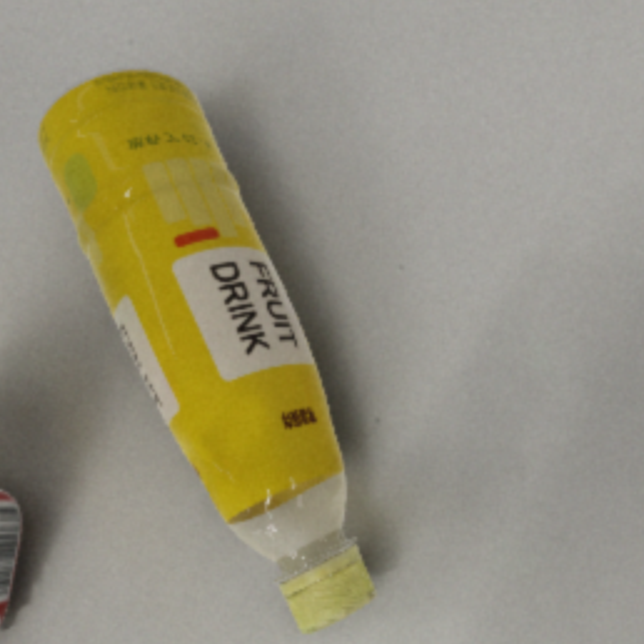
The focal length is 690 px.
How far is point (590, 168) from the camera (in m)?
0.30
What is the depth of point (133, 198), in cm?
24.9
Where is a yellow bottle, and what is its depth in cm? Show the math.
Pixel: (223, 333)
Opposite edges: (94, 74), (325, 578)
Size in pixels = √((325 - 94)² + (578 - 74)²) = 554 px
Actual size ≈ 20.1 cm
Distance = focal length · actual size / size in pixels = 690 · 20.1 / 554 = 25.0 cm
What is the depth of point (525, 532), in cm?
26.9
